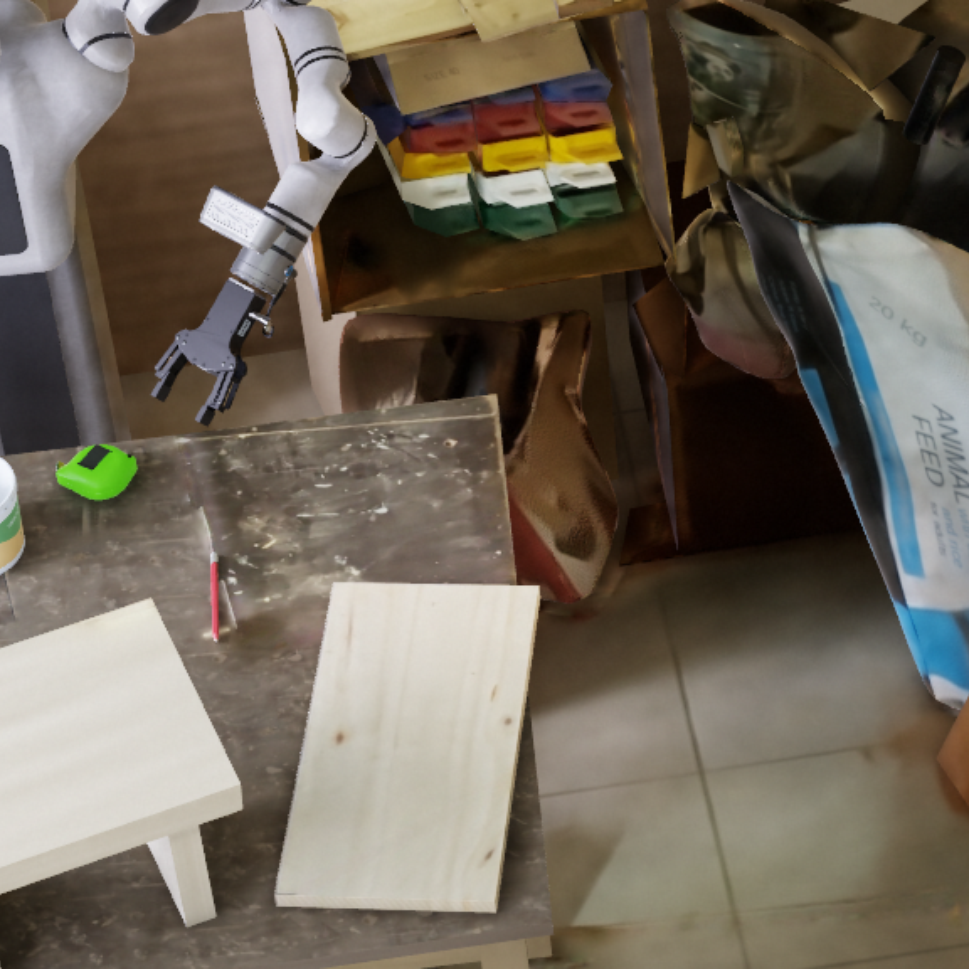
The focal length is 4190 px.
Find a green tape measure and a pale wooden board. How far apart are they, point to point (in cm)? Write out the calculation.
Green tape measure: at (91, 473), depth ~ 440.7 cm
Pale wooden board: at (426, 650), depth ~ 419.4 cm
Difference in the image plane ~ 39.4 cm
Depth difference = 440.7 - 419.4 = 21.3 cm
Straight-line distance = sqrt(difference in the image plane**2 + depth difference**2) = sqrt(39.4**2 + 21.3**2) = 44.8 cm
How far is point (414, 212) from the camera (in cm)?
518.4
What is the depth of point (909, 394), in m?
5.046
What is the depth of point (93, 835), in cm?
383.8
